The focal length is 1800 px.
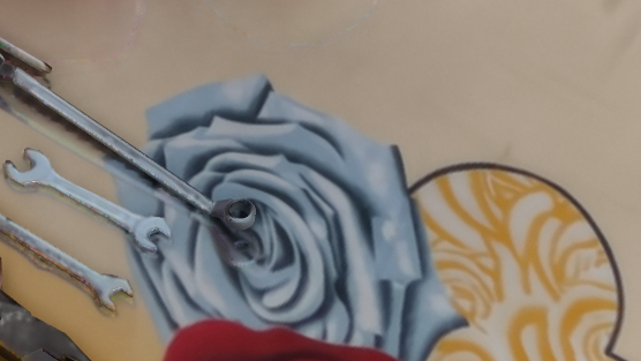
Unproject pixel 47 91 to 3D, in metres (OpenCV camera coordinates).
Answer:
(-0.168, -0.055, 1.112)

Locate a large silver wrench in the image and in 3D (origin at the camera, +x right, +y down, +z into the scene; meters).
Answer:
[29,84], at (-0.179, -0.059, 1.112)

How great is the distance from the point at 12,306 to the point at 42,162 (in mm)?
115

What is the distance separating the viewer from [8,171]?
3.545ft

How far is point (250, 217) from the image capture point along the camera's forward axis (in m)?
1.069

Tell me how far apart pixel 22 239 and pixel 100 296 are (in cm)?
6.0

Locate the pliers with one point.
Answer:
[2, 330]

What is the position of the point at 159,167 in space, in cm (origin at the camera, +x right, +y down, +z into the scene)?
(-9.8, -0.8, 109.5)

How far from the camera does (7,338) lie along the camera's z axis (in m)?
0.994

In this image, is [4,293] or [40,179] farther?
[40,179]

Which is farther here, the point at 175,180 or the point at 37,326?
the point at 175,180

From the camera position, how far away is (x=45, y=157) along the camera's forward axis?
1.092m

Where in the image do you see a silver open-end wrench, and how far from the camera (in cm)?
(155, 224), 107.4 cm

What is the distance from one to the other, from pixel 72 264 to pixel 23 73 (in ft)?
0.465

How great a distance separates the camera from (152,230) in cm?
107.1

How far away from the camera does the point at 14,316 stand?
100.4cm

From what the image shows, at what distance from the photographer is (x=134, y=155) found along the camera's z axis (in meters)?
1.097

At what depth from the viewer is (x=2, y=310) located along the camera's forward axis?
1006 mm

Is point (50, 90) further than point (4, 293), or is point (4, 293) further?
point (50, 90)
